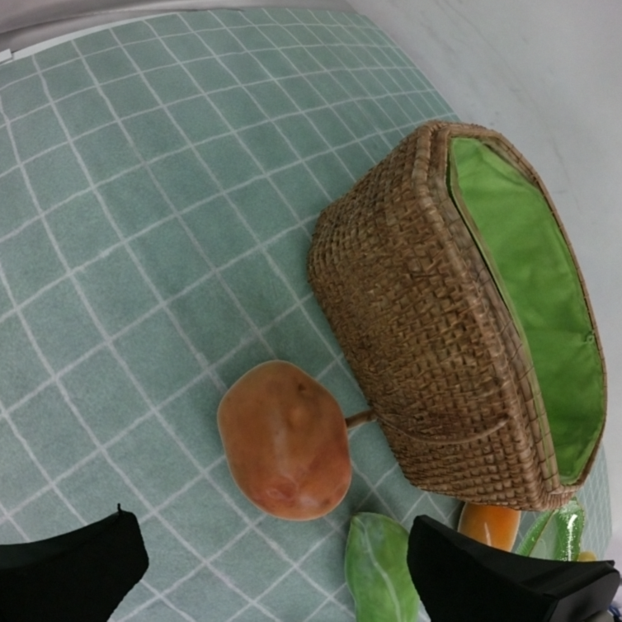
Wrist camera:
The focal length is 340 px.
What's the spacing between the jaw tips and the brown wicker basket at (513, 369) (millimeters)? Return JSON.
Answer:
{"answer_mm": 133}
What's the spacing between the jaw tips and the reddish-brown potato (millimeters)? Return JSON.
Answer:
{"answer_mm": 59}
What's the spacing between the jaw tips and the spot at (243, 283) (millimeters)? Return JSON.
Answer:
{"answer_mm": 157}
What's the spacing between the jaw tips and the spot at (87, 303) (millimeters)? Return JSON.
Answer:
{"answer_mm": 160}
